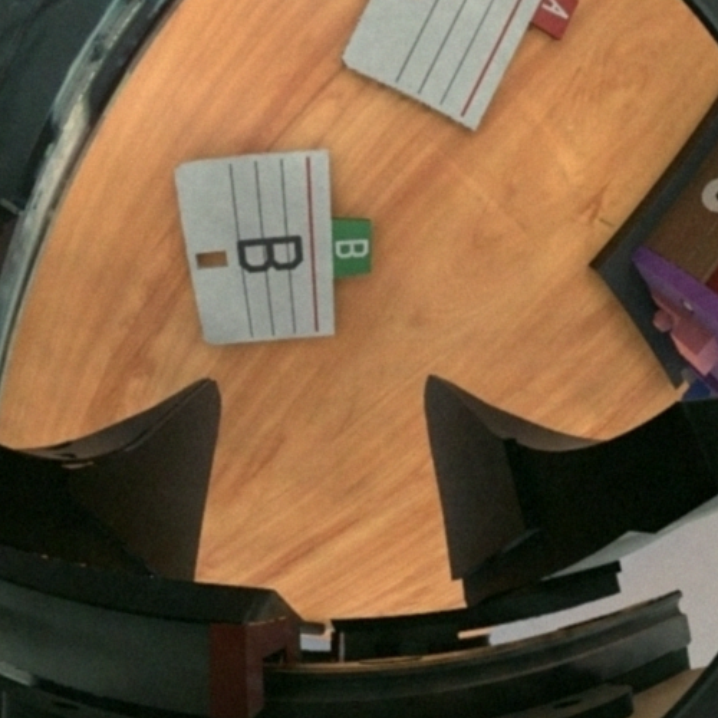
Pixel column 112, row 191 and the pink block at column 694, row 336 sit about 278 mm from each other.
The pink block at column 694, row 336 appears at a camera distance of 167 mm.
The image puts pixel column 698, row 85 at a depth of 146 mm.
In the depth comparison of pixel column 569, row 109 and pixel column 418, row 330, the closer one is pixel column 569, row 109.
